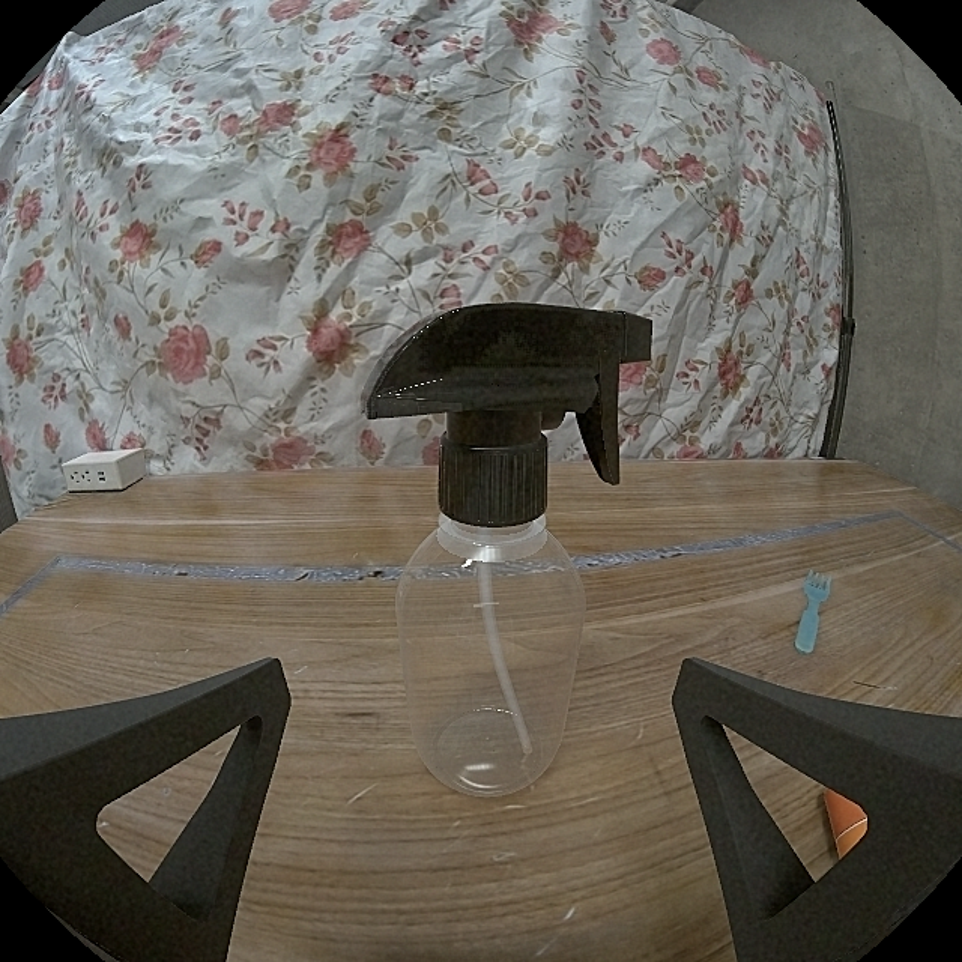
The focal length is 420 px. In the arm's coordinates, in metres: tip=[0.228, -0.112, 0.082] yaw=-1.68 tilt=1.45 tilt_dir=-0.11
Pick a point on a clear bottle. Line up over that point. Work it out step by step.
Clear bottle: pixel (456, 588)
Where the gripper would land: (479, 846)
Gap right in the picture ≈ -0.006 m
Gap up in the picture ≈ 0.029 m
Picture right, in the arm's axes = (cos(yaw), sin(yaw)) = (cos(-1.68), sin(-1.68)) = (-0.109, -0.994)
Picture up, in the arm's axes = (-sin(yaw), cos(yaw)) = (0.994, -0.109)
Move = gap right × picture right + gap up × picture up = -0.006 × (-0.109, -0.994) + 0.029 × (0.994, -0.109) = (0.029, 0.003) m
Goal = tip + move = (0.228, -0.112) + (0.029, 0.003) = (0.257, -0.109) m
Length of the move = √(0.029² + 0.003²) = 0.029 m
Already lined up (within 0.02 m)? 0.029 ≥ 0.02, so no
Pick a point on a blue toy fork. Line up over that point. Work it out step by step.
Blue toy fork: pixel (807, 638)
Where the gripper would land: (479, 846)
Gap right in the picture ≈ 0.218 m
Gap up in the picture ≈ 0.094 m
Picture right, in the arm's axes = (cos(yaw), sin(yaw)) = (cos(-1.68), sin(-1.68)) = (-0.109, -0.994)
Picture up, in the arm's axes = (-sin(yaw), cos(yaw)) = (0.994, -0.109)
Move = gap right × picture right + gap up × picture up = 0.218 × (-0.109, -0.994) + 0.094 × (0.994, -0.109) = (0.070, -0.227) m
Goal = tip + move = (0.228, -0.112) + (0.070, -0.227) = (0.298, -0.339) m
Length of the move = √(0.070² + (-0.227)²) = 0.238 m
Already lined up (within 0.02 m)? 0.238 ≥ 0.02, so no
